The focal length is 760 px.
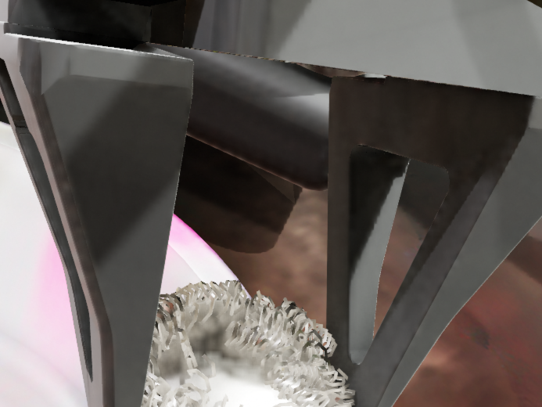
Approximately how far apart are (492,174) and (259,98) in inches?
12.85

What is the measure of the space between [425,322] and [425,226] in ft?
1.52

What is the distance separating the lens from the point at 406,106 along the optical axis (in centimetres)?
15.1

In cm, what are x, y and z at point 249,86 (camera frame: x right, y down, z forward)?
(-1.2, -6.7, 44.5)

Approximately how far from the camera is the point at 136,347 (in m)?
0.12

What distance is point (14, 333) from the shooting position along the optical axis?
13.97 inches

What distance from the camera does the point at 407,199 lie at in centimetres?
61.9

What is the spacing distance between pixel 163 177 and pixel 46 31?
27 mm

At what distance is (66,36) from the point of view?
0.11 metres

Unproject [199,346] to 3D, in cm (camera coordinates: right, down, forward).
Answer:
(-1.4, 2.8, 15.0)

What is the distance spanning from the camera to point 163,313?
152 mm

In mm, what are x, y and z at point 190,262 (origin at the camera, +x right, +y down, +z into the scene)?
(-33, 24, 313)

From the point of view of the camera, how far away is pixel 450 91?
0.456ft

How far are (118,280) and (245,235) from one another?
39.9 centimetres

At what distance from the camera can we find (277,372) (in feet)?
0.49

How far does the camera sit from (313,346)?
0.515 feet
